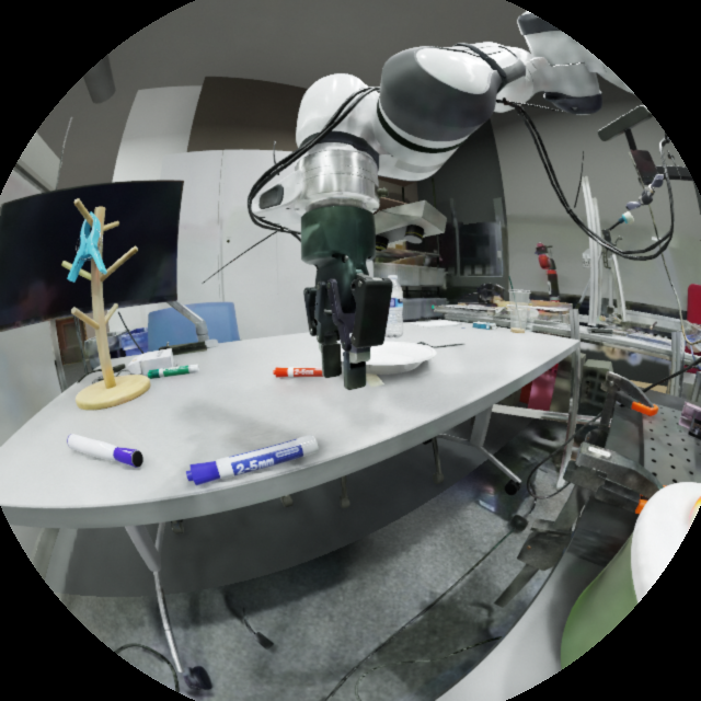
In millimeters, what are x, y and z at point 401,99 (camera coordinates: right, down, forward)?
(39, -193, 135)

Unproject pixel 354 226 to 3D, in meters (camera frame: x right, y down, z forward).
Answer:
(0.003, -0.110, 0.217)

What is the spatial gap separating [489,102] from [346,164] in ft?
0.462

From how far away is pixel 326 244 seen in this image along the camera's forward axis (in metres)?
0.218

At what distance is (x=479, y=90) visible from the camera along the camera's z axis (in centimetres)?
11.5

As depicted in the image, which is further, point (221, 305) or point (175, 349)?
point (221, 305)

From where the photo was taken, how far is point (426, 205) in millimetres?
228

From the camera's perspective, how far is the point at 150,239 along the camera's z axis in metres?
0.545

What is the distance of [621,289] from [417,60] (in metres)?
1.515

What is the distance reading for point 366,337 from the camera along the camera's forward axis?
0.216 m

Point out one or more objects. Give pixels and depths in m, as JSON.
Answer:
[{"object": "wooden stand", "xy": [111, 389], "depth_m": 0.334}, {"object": "blue clip", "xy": [87, 245], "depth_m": 0.253}, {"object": "white marker", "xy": [78, 443], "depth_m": 0.167}, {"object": "blue marker", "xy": [226, 471], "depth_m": 0.183}]

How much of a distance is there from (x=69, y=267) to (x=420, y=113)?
0.581 meters

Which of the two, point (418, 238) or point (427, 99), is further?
point (418, 238)

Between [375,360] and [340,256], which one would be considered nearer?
[340,256]

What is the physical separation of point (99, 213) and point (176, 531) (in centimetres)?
109.8

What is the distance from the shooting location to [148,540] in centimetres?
44.1

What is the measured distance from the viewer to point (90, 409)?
27.2 cm

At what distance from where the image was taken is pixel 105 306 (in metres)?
0.499
